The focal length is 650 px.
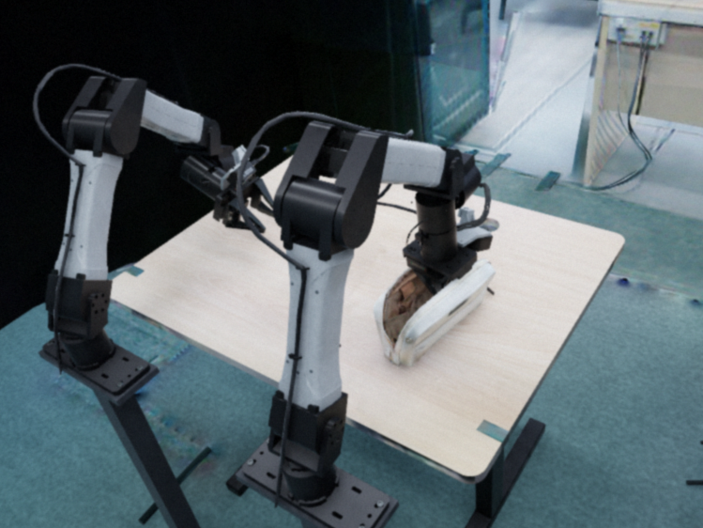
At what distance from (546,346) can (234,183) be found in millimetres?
618

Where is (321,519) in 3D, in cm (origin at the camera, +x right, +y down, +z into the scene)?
(-3.6, 31.2, 80.6)

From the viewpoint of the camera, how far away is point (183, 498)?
1.350 m

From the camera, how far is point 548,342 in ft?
3.302

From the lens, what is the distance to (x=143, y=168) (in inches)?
89.08

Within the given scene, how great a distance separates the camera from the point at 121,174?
87.16 inches

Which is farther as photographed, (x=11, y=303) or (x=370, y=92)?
(x=370, y=92)

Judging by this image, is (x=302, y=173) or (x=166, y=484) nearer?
(x=302, y=173)

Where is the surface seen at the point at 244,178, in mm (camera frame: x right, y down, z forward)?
(-191, -154, 1182)

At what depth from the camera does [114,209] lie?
2.266 meters

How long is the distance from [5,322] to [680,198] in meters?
2.366

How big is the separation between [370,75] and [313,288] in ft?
6.123

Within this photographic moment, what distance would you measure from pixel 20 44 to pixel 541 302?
1.643 m

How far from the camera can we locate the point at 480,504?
4.621 feet

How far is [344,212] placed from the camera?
25.85 inches

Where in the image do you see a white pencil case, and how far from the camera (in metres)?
(422,317), 0.941 metres

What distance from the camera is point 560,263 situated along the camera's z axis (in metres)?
1.151

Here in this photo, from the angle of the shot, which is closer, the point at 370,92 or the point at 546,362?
the point at 546,362
